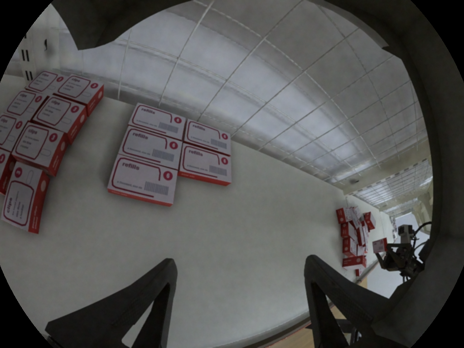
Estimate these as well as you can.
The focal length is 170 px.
Lining my fingers up with the point at <265, 306> takes a sideways move of 3.7 cm right.
Projected onto the approach axis, the distance from the fingertips to the staple box at pixel <140, 174> comes to 7.1 cm.
In the left-right direction, the paper clip box at pixel <63, 121> is displaced from the claw by 17.1 cm left.
The lateral move that lines the hand up with the staple box at pixel <140, 174> is 9.4 cm left.
The Euclidean distance from the gripper fingertips to the point at <328, 155> is 40.4 cm.
Right now, the point at <112, 42> is 28.7 cm from the gripper tips.
Measured along the approach axis, the fingertips are short of the paper clip box at pixel <63, 121> by 4.7 cm.
From the wrist cam's viewpoint, getting the tool on the paper clip box at pixel <63, 121> means going up.
